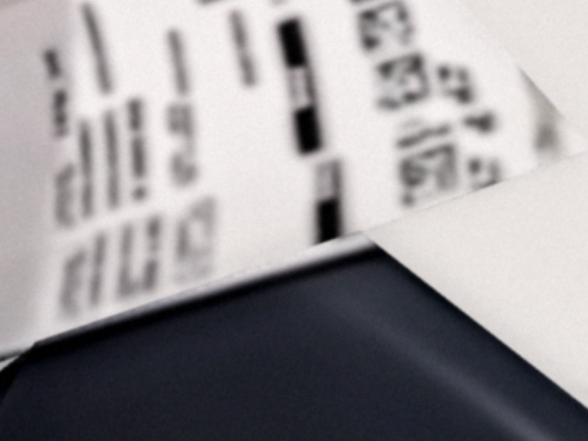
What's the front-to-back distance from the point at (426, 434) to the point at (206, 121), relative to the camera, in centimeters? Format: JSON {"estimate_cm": 5.5}
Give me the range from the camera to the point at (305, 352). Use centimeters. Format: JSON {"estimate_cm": 22.9}
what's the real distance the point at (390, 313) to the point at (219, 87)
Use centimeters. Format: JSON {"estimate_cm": 10.0}
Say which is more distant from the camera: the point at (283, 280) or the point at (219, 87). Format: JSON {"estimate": "point at (219, 87)"}
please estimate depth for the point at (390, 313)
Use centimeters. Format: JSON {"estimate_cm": 22.6}
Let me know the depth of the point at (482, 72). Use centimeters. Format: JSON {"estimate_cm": 25.2}
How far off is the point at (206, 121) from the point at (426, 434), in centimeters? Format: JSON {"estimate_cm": 12.5}
